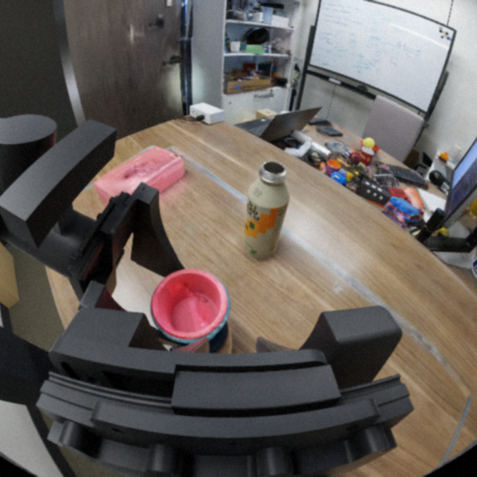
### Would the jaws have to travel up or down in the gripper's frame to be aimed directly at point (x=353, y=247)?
down

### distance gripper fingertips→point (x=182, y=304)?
4.4 inches

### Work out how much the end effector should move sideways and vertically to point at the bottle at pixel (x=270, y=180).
right by 2.1 inches, up by 2.5 inches

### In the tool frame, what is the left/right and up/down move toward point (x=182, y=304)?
left by 2.2 inches, down by 1.7 inches

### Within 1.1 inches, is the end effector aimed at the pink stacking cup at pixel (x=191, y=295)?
no

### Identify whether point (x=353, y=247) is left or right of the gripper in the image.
right

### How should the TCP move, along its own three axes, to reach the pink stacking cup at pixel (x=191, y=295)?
left by 1.8 inches, down by 1.4 inches, forward by 3.7 inches

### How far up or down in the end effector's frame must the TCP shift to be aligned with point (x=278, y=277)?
down by 4.5 inches

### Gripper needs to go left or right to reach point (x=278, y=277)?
right

